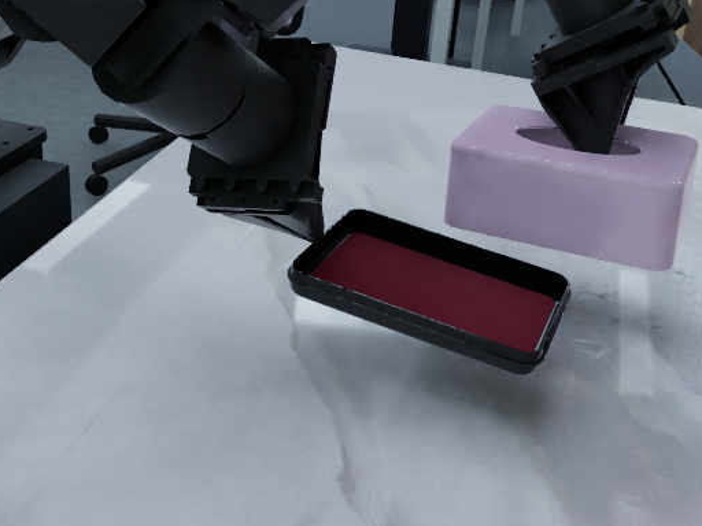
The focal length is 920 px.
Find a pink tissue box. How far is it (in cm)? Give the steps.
Location: (565, 197)
Endpoints: (448, 166), (689, 206)
Size in pixels = sqrt((689 - 448)**2 + (206 - 166)**2) = 244 px
Actual size ~ 16.2 cm
Depth = focal length * actual size / size in pixels = 920 * 16.2 / 244 = 61.1 cm
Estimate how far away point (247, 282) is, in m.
0.683
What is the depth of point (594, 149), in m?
0.664
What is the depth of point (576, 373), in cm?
61.9
